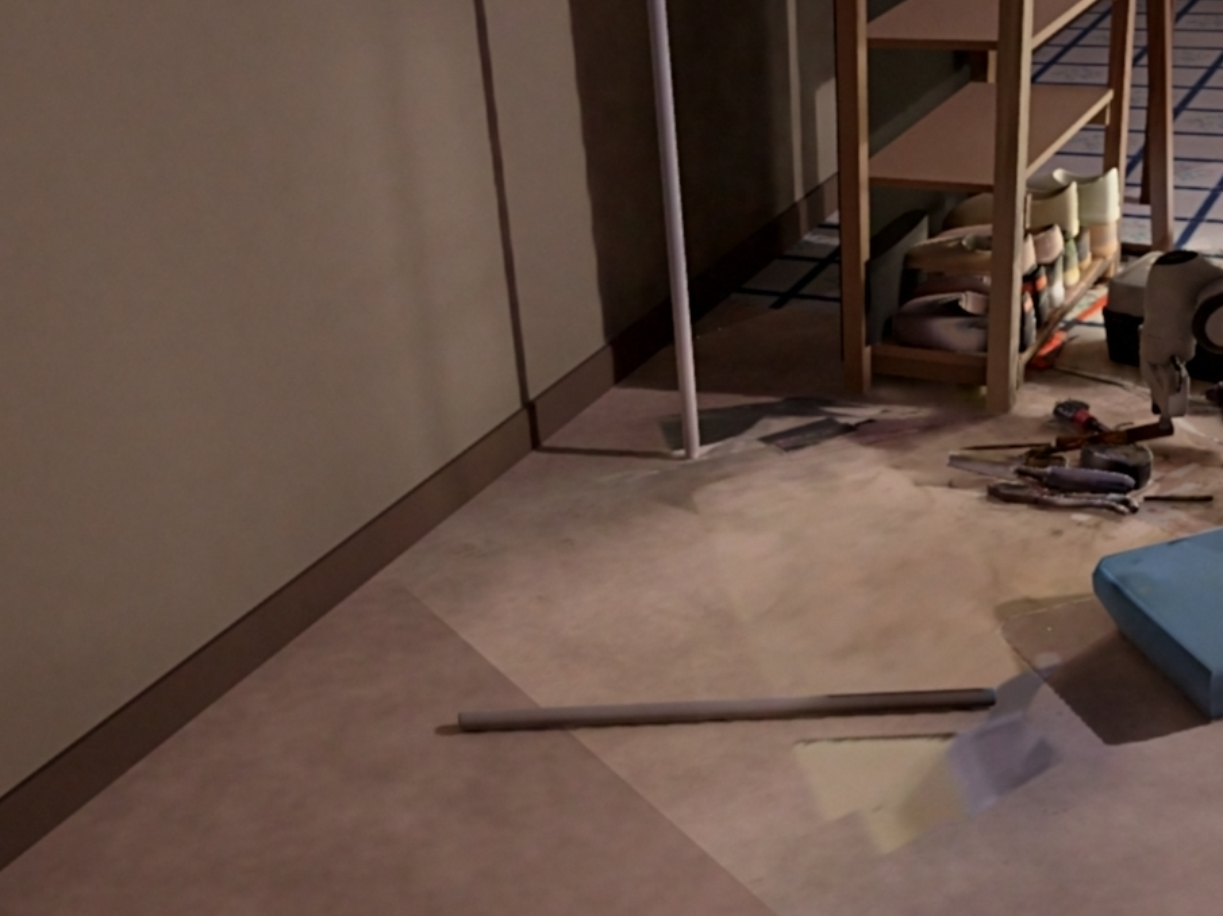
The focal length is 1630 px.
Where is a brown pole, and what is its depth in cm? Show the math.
Location: (856, 704)
Endpoints: (458, 720), (995, 696)
Size in the image = sqrt((995 - 458)**2 + (720 - 696)**2) = 538 px
Physical size ~ 75.8 cm
Distance = focal length * physical size / size in the image = 1630 * 75.8 / 538 = 229.7 cm
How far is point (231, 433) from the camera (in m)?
2.426
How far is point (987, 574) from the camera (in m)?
2.581
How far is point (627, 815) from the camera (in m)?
2.160
